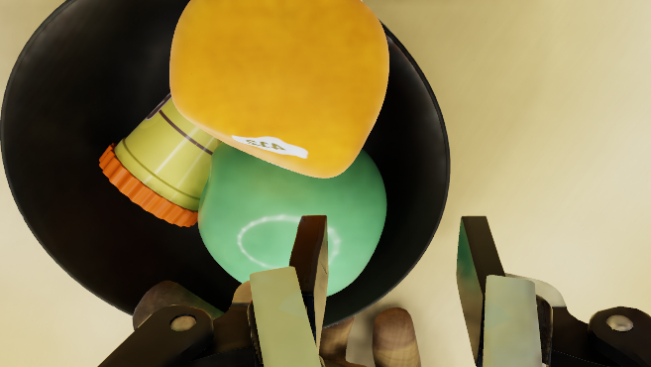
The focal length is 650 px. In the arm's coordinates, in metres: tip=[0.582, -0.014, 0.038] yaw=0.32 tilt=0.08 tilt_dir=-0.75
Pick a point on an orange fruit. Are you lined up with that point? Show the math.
Orange fruit: at (297, 71)
Where the gripper would land: (374, 78)
Gap right in the picture ≈ -0.025 m
Gap up in the picture ≈ 0.041 m
Picture right, in the arm's axes = (cos(yaw), sin(yaw)) = (cos(0.32), sin(0.32)) = (0.949, 0.315)
Picture up, in the arm's axes = (-sin(yaw), cos(yaw)) = (-0.315, 0.949)
Move = gap right * picture right + gap up * picture up = -0.025 * (0.949, 0.315) + 0.041 * (-0.315, 0.949) = (-0.037, 0.031) m
Target = tip + move = (0.582, -0.014) + (-0.037, 0.031) = (0.545, 0.017) m
Length of the move = sqrt((-0.037)^2 + 0.031^2) = 0.048 m
Lined up (within 0.02 m)? 0.048 >= 0.02, so no
